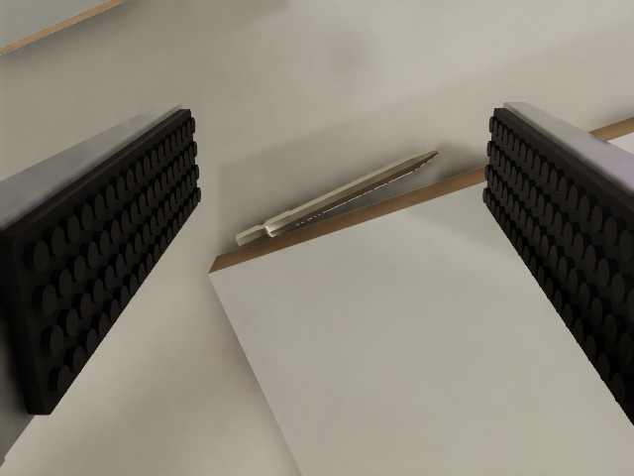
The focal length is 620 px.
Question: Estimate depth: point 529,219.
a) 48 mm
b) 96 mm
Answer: b

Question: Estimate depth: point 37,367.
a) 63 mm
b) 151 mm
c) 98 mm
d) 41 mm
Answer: a

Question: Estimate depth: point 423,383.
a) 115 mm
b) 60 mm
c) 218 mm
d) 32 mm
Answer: c

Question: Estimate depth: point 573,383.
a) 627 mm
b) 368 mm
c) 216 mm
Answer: c

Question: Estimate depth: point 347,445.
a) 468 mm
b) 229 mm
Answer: b

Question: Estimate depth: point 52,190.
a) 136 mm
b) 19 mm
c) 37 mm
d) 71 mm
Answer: d

